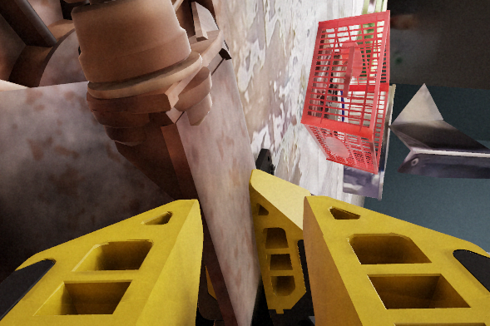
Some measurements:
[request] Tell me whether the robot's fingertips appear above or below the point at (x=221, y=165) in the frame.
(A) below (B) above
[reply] (A) below
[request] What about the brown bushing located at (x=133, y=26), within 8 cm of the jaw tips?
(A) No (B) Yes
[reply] (B) Yes
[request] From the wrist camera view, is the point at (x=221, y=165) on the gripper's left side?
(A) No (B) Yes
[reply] (B) Yes
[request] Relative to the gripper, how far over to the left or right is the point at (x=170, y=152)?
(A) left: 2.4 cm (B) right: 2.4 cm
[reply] (A) left: 2.4 cm
